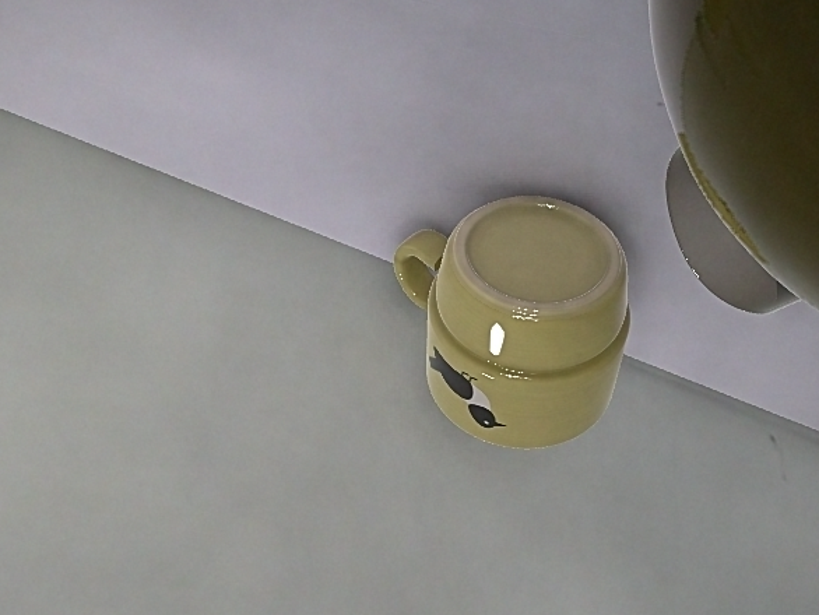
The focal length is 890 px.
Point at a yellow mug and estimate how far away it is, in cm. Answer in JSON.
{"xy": [517, 298], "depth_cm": 33.1}
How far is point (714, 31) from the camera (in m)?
0.097
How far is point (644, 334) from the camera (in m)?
0.469
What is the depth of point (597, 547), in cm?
44.3
